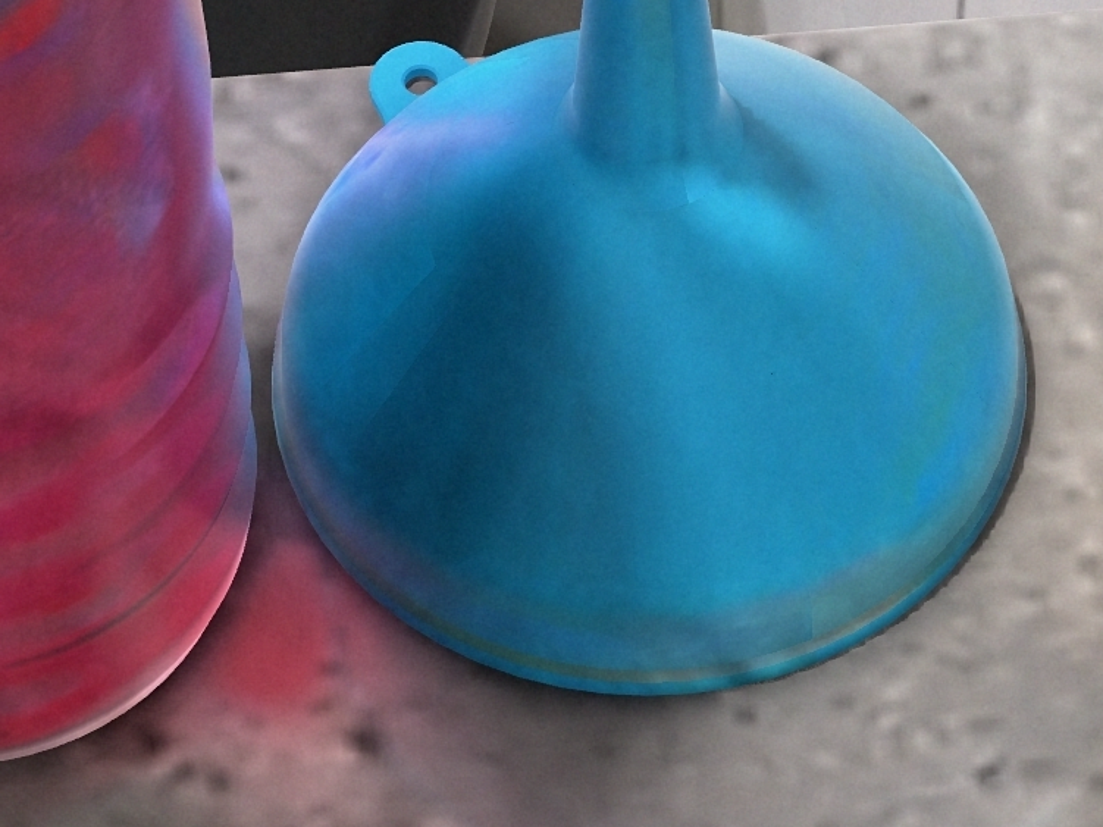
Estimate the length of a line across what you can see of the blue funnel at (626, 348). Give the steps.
Actual size ≈ 7.3 cm
Endpoints: (355, 155), (945, 575)
Size in the image = √((945 - 355)² + (575 - 155)²) = 724 px
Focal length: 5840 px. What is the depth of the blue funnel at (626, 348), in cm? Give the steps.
Depth = focal length × actual size / size in the image = 5840 × 7.3 / 724 = 58.9 cm
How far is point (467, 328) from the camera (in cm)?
56.9
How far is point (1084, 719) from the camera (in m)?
0.58
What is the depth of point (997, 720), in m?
0.58
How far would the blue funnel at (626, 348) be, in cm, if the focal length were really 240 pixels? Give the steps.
Depth = focal length × actual size / size in the image = 240 × 7.3 / 724 = 2.4 cm
